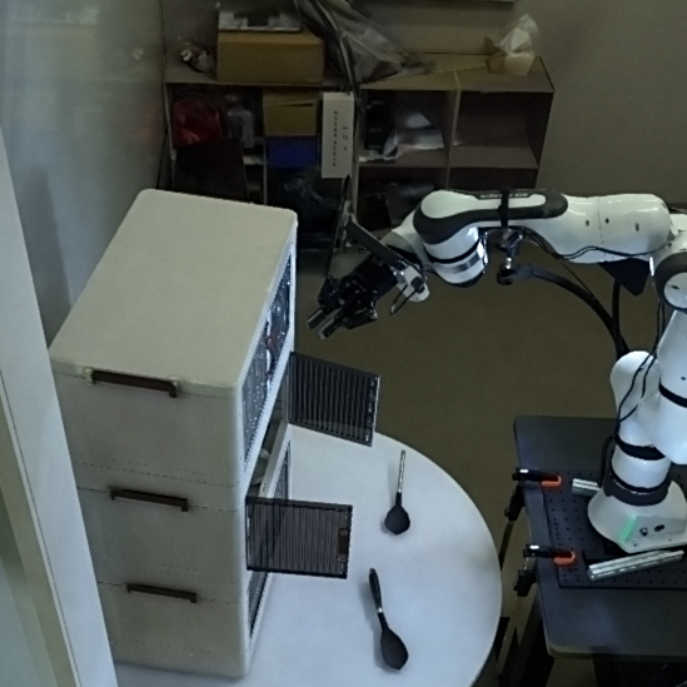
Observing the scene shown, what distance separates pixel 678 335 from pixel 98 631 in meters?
1.068

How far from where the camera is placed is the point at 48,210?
1.857m

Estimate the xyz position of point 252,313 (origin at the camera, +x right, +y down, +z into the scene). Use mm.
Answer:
(-145, -48, 1626)

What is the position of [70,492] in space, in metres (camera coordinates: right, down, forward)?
(-0.329, 0.180, 1.243)

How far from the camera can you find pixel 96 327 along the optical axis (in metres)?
1.583

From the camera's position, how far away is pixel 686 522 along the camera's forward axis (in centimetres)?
204.7

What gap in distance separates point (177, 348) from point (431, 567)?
3.202 feet

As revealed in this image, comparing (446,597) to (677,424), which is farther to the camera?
(446,597)

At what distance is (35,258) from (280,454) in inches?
25.43

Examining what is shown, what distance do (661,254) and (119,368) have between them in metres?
0.891

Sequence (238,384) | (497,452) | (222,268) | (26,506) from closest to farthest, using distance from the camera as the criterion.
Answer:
(26,506)
(238,384)
(222,268)
(497,452)

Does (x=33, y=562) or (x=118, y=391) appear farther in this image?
(x=118, y=391)

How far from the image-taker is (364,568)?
2.256 m

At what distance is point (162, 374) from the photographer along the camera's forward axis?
1.512 metres

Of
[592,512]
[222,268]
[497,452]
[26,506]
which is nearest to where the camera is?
[26,506]

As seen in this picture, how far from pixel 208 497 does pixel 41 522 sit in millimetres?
594

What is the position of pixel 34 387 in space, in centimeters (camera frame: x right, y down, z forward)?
(-31.8, 4.5, 106.2)

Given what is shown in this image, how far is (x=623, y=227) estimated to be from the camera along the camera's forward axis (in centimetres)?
163.4

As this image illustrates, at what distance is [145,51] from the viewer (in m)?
3.312

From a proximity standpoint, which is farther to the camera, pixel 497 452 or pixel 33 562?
pixel 497 452

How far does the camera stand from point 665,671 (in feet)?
4.964

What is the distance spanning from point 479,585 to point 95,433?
101.1 cm

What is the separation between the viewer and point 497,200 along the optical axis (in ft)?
5.506
